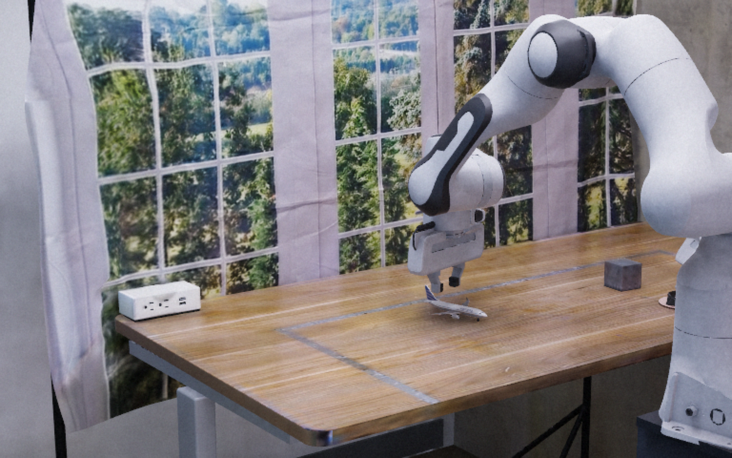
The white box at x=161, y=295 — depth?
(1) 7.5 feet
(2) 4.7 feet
(1)
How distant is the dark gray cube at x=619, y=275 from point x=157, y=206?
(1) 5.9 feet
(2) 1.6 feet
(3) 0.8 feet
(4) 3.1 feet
(4)
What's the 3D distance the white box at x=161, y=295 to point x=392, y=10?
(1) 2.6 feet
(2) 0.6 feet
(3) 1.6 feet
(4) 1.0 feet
(1)
